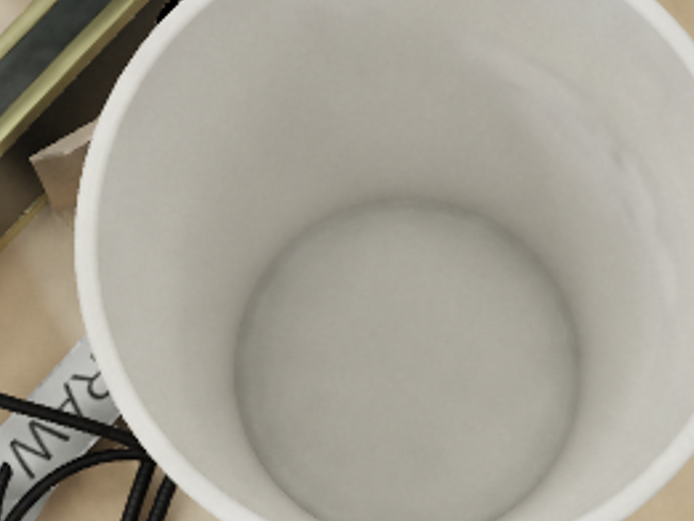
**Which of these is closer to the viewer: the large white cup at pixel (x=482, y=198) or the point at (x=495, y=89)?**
the point at (x=495, y=89)

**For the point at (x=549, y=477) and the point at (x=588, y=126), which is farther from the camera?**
the point at (x=549, y=477)

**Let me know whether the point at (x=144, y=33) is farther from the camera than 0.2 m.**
yes

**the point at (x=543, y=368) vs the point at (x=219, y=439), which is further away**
the point at (x=543, y=368)

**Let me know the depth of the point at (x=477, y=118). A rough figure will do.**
0.30 m

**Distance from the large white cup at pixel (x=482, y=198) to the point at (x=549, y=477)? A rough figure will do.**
0.06 m

